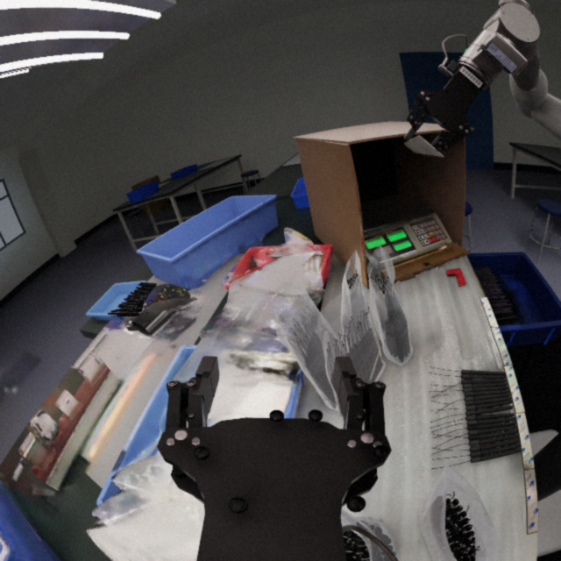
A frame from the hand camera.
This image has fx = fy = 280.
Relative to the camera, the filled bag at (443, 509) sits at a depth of 15.5 centimetres.
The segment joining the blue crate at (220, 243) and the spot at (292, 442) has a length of 100.9 centimetres.
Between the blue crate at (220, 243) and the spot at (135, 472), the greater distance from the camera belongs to the blue crate at (220, 243).
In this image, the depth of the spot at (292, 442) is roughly 9.5 centimetres.
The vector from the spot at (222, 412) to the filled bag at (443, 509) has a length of 38.5 centimetres.
